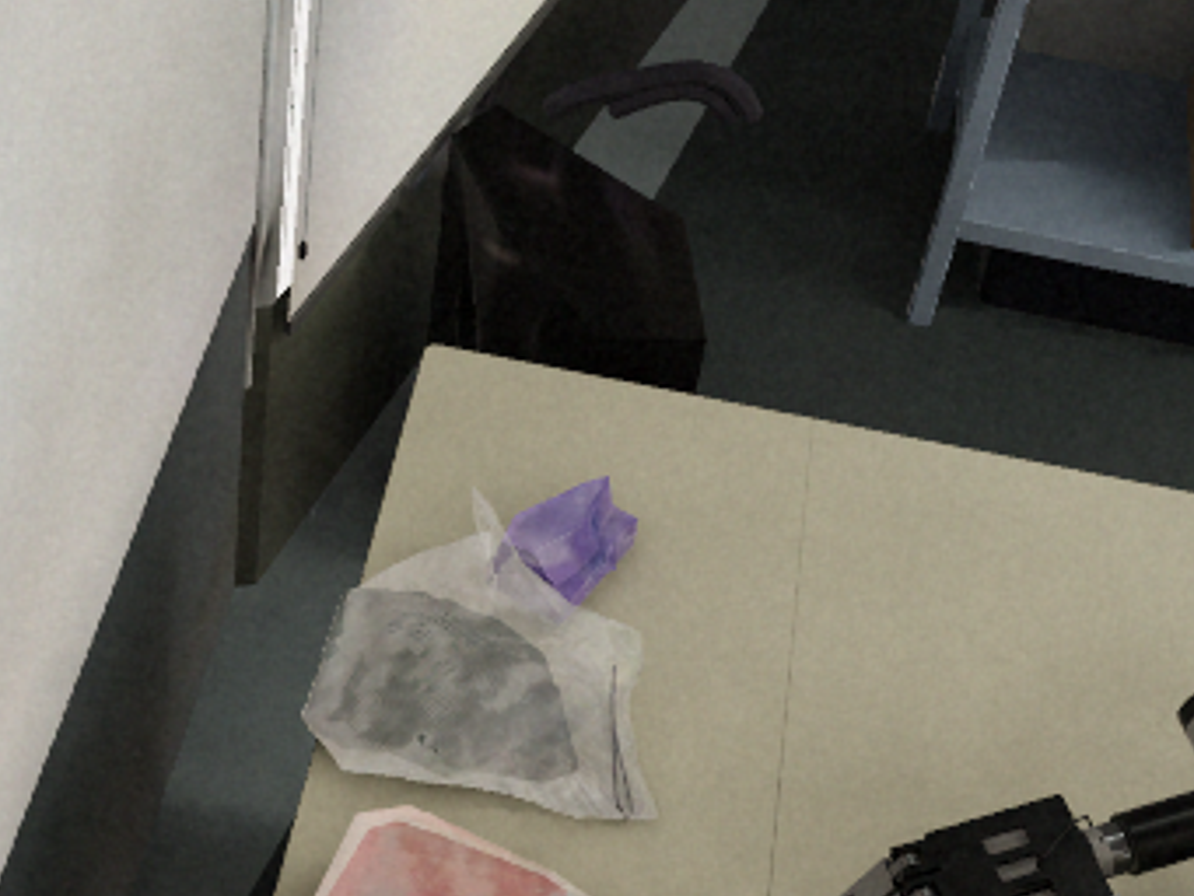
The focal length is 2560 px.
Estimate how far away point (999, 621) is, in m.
2.399
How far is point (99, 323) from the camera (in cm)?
213.3
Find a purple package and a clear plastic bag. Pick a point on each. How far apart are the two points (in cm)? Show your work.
Purple package: at (586, 544), depth: about 233.7 cm
Clear plastic bag: at (547, 666), depth: about 220.3 cm
Gap in the image plane: about 9.0 cm
Depth gap = 233.7 - 220.3 = 13.4 cm
Distance = sqrt(gap in the image plane^2 + depth gap^2) = sqrt(9.0^2 + 13.4^2) = 16.1 cm
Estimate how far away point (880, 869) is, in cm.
200.7
